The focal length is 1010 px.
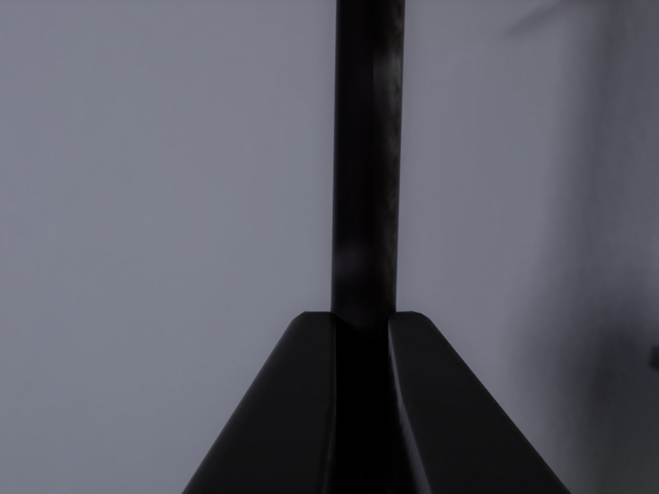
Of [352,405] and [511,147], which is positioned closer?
[352,405]

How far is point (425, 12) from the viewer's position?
0.114 meters

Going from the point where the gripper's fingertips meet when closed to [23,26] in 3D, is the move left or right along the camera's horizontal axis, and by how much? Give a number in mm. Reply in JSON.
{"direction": "left", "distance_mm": 37}

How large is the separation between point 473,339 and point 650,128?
0.113 feet

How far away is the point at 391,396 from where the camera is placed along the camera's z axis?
0.075 meters

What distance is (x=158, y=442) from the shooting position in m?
0.139

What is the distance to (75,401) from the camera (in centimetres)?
13.6

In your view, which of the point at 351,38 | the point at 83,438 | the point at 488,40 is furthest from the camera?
the point at 83,438

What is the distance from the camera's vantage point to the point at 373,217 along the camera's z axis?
7.5 cm

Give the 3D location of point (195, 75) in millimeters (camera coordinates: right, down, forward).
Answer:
(-15, -20, 117)

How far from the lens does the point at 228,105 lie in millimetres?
119

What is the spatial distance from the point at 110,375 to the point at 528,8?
71 mm

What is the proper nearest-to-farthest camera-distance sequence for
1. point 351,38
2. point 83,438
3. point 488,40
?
1. point 351,38
2. point 488,40
3. point 83,438

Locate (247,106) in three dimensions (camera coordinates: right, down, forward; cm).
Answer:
(-1.0, -1.6, 11.9)

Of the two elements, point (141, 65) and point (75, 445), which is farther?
point (75, 445)

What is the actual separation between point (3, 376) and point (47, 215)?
2.5cm

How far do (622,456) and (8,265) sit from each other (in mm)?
86

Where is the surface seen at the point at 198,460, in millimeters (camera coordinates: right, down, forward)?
(-18, 29, 140)

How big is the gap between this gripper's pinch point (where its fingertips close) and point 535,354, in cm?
5.3

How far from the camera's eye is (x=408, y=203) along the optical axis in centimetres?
12.4

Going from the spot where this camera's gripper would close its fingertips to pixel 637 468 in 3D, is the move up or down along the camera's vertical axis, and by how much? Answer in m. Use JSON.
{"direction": "down", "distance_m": 0.020}

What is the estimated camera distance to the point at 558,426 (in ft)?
0.451

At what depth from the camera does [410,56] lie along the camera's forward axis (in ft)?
0.381

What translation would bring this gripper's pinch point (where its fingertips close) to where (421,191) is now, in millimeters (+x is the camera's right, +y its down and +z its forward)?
(9, -17, 37)

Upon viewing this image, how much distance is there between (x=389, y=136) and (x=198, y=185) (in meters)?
0.054

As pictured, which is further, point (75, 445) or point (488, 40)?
point (75, 445)

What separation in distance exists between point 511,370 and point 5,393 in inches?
2.66
